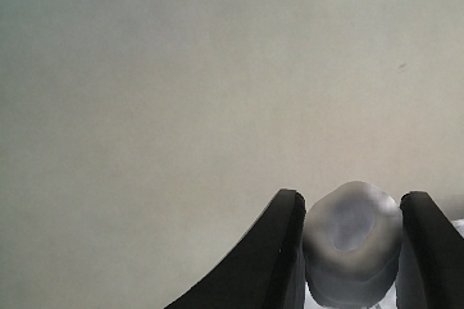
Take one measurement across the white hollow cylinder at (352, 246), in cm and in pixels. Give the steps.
True size ≈ 1.7 cm
Edges: (302, 246), (401, 246)
Size in pixels = 401 − 302 = 99 px
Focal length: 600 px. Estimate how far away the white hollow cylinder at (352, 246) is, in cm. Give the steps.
Depth = focal length × true size ÷ size in pixels = 600 × 1.7 ÷ 99 = 10.3 cm
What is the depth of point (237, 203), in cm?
22.1
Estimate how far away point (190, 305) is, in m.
0.076
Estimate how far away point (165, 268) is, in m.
0.238
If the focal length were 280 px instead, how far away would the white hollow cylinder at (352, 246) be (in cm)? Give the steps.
Depth = focal length × true size ÷ size in pixels = 280 × 1.7 ÷ 99 = 4.8 cm
